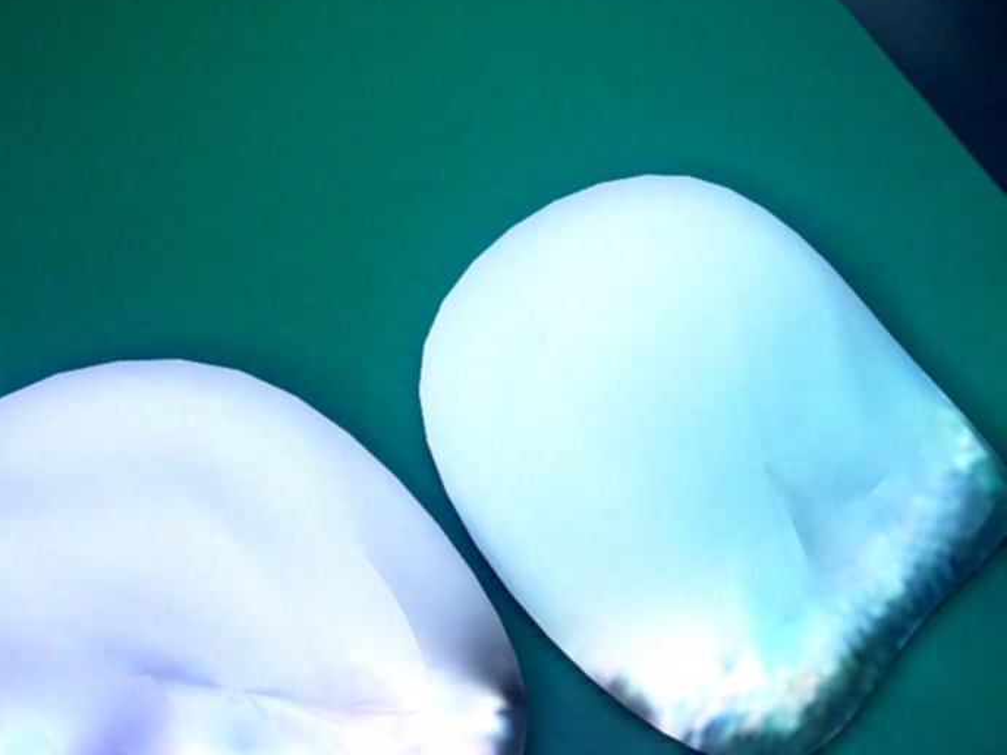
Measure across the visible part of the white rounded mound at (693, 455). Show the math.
Real span ≈ 15.2 cm
Edge pixels: (500, 238), (885, 670)
Span in pixels = √((885 - 500)² + (670 - 238)²) = 579 px
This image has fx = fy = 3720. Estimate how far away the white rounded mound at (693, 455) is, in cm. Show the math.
Distance = focal length × real span / span in pixels = 3720 × 15.2 / 579 = 97.7 cm
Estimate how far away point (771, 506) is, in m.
0.898
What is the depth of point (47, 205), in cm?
97.5
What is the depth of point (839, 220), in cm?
96.1
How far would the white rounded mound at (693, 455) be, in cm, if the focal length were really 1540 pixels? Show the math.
Distance = focal length × real span / span in pixels = 1540 × 15.2 / 579 = 40.4 cm
